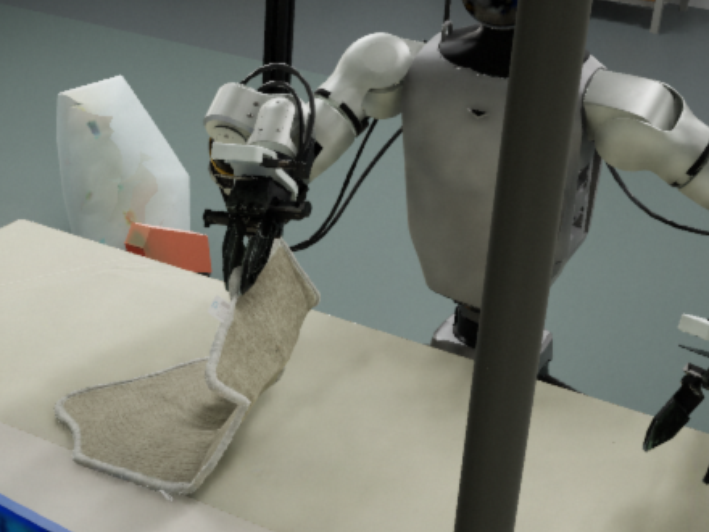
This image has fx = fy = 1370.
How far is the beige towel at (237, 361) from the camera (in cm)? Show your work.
True size: about 28.0 cm
Opposite edges: (93, 470), (320, 300)
Size in pixels = sqrt((320 - 93)^2 + (470 - 300)^2) = 284 px
Depth = focal length * true size / size in pixels = 1370 * 28.0 / 284 = 135.1 cm
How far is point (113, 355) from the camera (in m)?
1.518
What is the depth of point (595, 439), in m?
1.399
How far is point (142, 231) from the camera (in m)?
3.108
